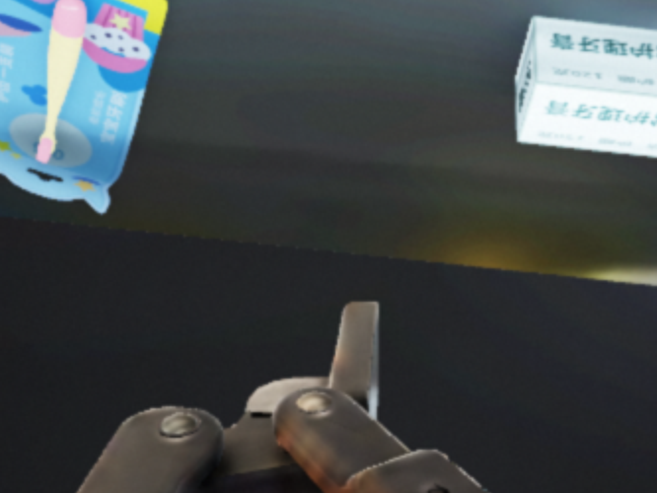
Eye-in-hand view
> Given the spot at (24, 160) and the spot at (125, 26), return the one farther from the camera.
the spot at (24, 160)
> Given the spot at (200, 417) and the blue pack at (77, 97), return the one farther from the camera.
the blue pack at (77, 97)
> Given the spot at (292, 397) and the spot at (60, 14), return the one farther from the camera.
the spot at (60, 14)
